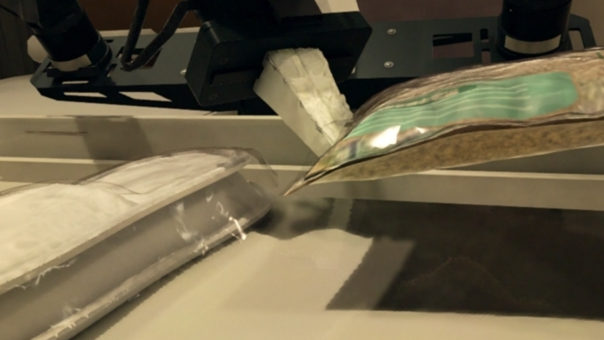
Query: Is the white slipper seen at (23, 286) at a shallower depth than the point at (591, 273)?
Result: yes
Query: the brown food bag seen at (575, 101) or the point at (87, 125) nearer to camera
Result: the brown food bag seen at (575, 101)
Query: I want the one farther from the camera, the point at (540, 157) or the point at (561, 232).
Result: the point at (540, 157)
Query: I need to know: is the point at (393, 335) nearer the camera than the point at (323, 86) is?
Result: yes
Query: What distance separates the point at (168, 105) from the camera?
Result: ~82.0 cm
